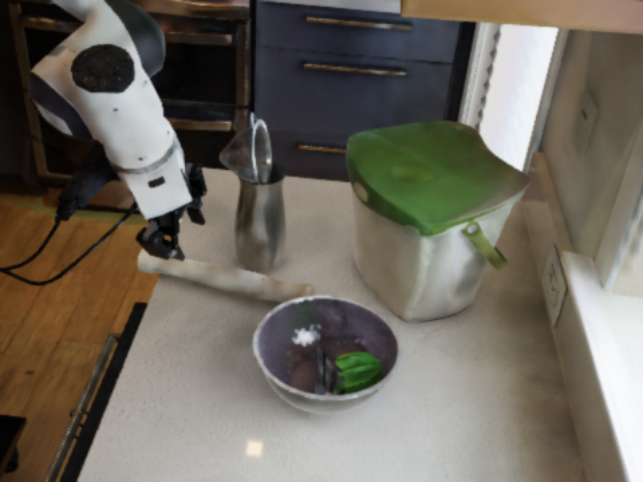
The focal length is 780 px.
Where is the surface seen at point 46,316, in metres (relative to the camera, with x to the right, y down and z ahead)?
(-0.867, 0.239, 2.478)

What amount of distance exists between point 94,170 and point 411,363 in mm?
514

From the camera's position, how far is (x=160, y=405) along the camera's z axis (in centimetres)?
103.4

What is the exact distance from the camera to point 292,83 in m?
2.603

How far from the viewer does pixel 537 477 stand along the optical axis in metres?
0.978

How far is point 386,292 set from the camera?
1.205 metres

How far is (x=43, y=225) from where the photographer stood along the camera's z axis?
2864mm

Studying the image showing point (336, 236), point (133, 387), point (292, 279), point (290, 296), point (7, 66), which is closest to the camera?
point (133, 387)

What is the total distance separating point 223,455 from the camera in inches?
38.36

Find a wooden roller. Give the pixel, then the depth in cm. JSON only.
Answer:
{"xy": [260, 283], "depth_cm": 119.1}

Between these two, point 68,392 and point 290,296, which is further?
point 68,392

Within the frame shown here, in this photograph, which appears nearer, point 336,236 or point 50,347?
point 336,236

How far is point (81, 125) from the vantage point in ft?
3.007

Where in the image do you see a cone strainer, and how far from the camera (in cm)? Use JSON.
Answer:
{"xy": [252, 165], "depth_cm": 115.4}

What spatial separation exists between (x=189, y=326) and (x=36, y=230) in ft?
6.158

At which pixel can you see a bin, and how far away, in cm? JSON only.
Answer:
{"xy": [409, 210], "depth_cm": 105.8}

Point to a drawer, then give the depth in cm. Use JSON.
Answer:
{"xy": [286, 31], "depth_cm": 249.7}

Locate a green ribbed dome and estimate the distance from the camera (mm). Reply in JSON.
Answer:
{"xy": [369, 368], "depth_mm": 1044}

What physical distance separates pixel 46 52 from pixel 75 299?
0.795m

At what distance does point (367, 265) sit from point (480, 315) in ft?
0.635

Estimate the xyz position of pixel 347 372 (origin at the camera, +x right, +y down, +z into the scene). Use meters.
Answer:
(0.035, 0.175, 1.035)

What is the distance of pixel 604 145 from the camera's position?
1.098 meters
